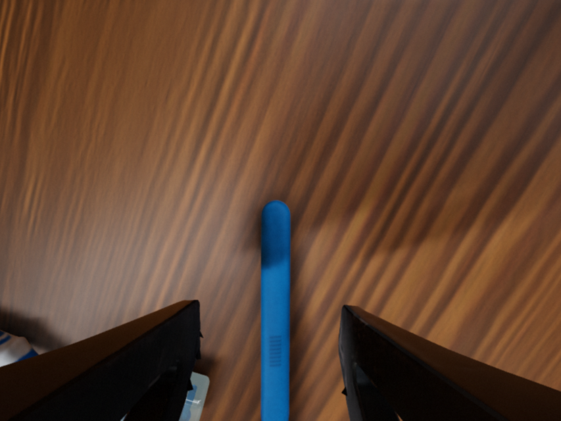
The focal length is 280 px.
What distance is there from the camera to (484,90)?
0.09 meters

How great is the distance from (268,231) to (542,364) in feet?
0.43

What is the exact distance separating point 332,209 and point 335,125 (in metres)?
0.03

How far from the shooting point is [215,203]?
0.325ft

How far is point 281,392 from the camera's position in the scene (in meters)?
0.10

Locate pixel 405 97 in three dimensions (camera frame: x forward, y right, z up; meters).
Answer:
(0.093, 0.041, 0.038)

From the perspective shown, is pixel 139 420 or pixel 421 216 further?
pixel 421 216

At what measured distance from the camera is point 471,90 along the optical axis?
9.3 centimetres

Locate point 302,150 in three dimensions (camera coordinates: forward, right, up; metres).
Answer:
(0.096, 0.007, 0.021)

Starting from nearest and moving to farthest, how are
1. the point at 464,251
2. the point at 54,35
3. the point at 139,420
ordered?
the point at 139,420
the point at 54,35
the point at 464,251

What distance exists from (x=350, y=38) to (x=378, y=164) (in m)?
0.04

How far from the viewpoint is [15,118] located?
0.09m

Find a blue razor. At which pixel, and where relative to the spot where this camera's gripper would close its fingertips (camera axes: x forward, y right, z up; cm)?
(278, 243), offset (1.8, 0.2, 2.1)

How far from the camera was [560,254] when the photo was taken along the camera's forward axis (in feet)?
0.36

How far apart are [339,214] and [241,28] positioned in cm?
6.9

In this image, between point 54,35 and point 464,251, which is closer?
point 54,35

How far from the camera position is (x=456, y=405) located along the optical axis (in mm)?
29

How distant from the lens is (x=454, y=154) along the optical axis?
98mm
